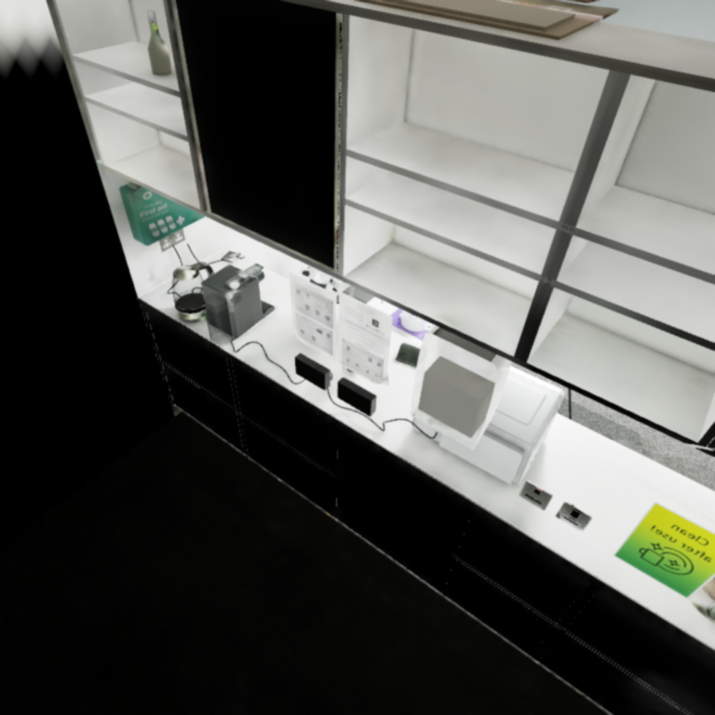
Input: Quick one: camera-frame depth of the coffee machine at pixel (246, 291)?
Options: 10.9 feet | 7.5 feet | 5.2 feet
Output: 7.5 feet
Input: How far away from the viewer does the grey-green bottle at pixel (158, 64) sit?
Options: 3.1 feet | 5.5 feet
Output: 5.5 feet
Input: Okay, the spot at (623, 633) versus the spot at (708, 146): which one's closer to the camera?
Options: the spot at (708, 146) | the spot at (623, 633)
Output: the spot at (708, 146)
